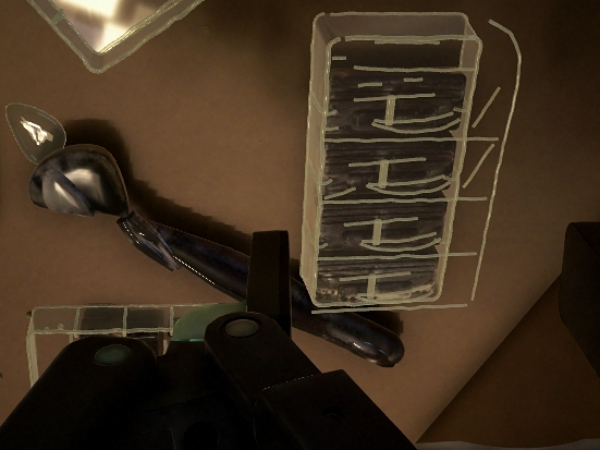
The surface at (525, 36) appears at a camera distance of twenty-two centimetres.
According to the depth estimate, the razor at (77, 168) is twenty centimetres from the camera.
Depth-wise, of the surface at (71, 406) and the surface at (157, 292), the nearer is the surface at (71, 406).
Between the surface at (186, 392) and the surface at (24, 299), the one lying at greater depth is the surface at (24, 299).
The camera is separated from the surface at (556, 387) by twenty-four centimetres.
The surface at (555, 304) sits twenty-five centimetres from the camera.
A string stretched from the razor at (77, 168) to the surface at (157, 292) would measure five centimetres.
